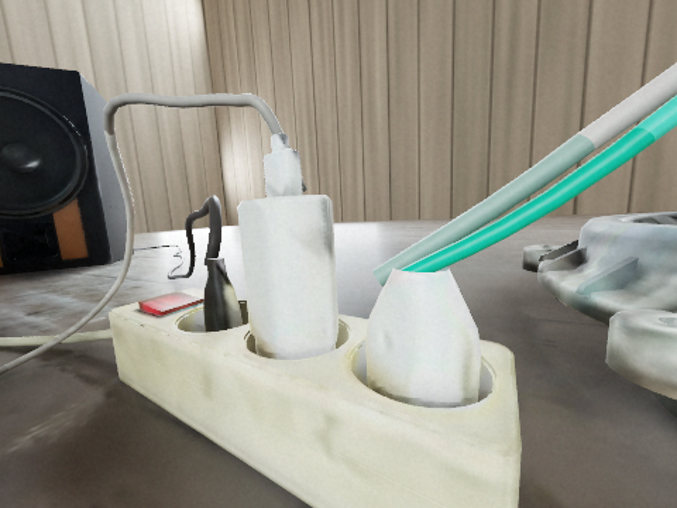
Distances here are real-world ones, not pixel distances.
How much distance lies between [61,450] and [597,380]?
0.232m

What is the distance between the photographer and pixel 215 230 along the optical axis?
4.89 inches

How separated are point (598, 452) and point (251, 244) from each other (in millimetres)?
137

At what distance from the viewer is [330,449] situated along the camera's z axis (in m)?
0.073

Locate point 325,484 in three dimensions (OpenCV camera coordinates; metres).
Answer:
(-0.004, 0.064, 0.076)

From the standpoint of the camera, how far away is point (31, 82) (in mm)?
477

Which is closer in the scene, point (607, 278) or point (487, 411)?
point (487, 411)

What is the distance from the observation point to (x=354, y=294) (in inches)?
11.23

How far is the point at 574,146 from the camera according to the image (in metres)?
0.069

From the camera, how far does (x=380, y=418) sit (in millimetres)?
64

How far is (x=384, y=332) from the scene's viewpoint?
0.244 ft

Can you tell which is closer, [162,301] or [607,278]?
[607,278]

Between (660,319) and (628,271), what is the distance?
0.085 ft

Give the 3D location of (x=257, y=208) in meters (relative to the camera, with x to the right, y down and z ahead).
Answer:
(-0.027, -0.015, 0.089)

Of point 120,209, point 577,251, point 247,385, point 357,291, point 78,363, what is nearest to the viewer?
point 247,385

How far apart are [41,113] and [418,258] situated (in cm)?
76.0

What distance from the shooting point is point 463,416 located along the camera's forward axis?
0.201ft
